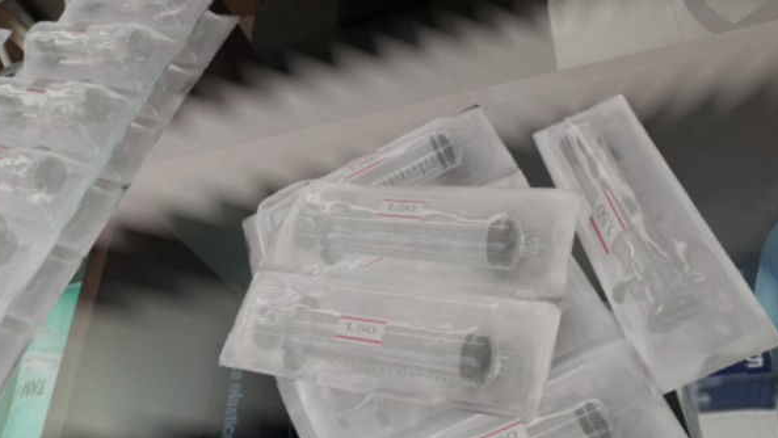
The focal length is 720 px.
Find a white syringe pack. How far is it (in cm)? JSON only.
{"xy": [638, 231], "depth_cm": 28.3}
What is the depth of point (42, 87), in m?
0.454
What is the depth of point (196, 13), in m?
0.478
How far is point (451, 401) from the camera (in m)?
0.280
